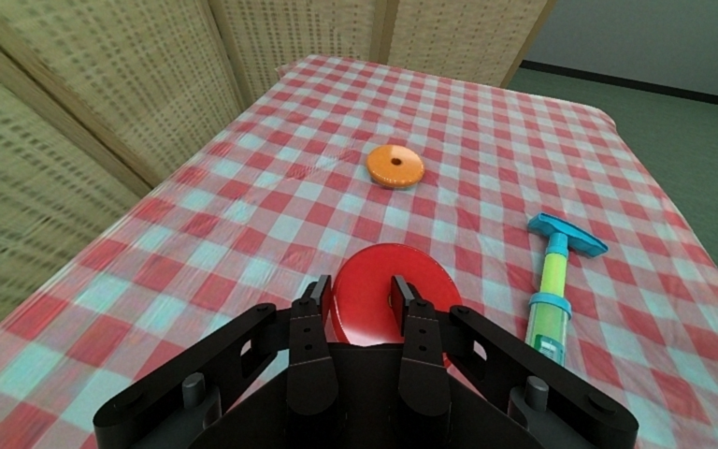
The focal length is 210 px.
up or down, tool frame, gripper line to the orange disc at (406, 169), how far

0.102 m up

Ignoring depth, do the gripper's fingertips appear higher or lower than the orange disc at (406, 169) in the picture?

Lower

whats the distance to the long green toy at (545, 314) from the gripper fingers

About 0.178 m

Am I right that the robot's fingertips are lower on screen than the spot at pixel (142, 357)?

No

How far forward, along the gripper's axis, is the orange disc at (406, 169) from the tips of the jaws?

About 0.176 m

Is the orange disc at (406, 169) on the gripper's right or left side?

Right

